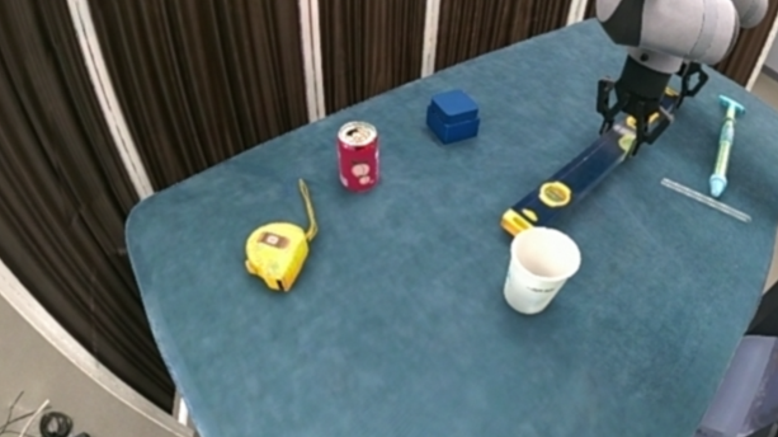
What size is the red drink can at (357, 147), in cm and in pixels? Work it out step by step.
Real span: about 9.3 cm
Edge pixels: (357, 121), (357, 191)
Apparent span = 191 - 121 = 70 px
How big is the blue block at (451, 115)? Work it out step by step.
Real span: about 8.2 cm
Edge pixels: (447, 91), (457, 142)
Apparent span = sqrt((457 - 447)^2 + (142 - 91)^2) = 52 px
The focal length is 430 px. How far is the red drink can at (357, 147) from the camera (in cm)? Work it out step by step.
Distance from the camera = focal length * real span / apparent span = 430 * 9.3 / 70 = 57.1 cm
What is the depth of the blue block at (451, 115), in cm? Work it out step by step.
Distance from the camera = focal length * real span / apparent span = 430 * 8.2 / 52 = 67.8 cm
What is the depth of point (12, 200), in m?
0.417
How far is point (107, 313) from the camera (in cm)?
64.1
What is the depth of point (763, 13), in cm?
53.5
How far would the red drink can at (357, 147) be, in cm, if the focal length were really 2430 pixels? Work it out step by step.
Distance from the camera = focal length * real span / apparent span = 2430 * 9.3 / 70 = 322.8 cm
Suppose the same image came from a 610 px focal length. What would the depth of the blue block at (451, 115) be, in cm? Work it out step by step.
Distance from the camera = focal length * real span / apparent span = 610 * 8.2 / 52 = 96.2 cm
